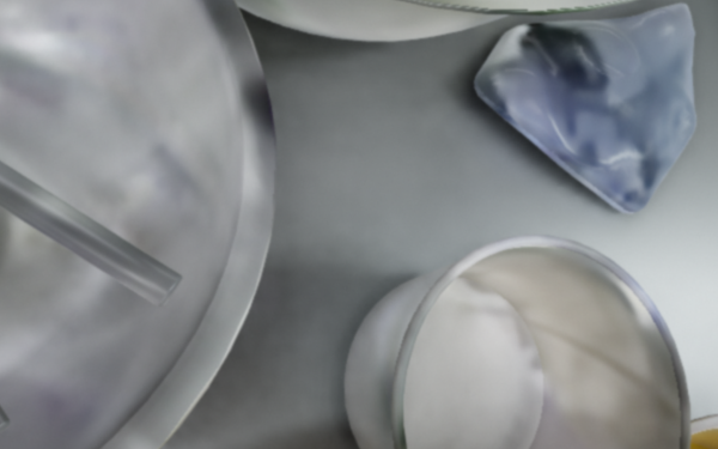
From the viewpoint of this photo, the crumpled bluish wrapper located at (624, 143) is 0.299 m away.
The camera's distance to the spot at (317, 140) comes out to 0.271 m.
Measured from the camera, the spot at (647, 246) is 0.323 m away.
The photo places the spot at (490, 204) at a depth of 0.295 m.
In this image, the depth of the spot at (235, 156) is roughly 0.172 m.
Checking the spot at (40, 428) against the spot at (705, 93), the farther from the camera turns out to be the spot at (705, 93).
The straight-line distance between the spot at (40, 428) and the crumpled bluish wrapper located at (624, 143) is 0.309 m.
